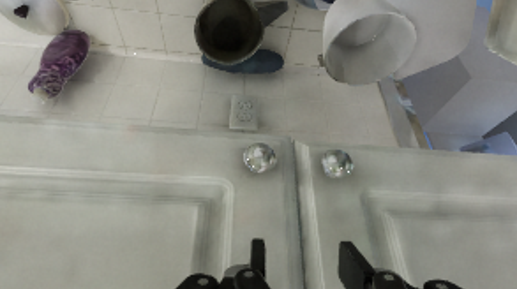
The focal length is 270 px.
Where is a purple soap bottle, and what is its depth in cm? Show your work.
Pixel: (43, 87)
Endpoints: (42, 54), (71, 75)
Apparent size = sqrt((71 - 42)**2 + (75 - 54)**2) = 36 px
Physical size ~ 8.8 cm
Distance from the camera = focal length * physical size / apparent size = 270 * 8.8 / 36 = 66.0 cm
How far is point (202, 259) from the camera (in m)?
0.221
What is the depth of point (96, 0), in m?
0.652
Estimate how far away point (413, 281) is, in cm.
23.2
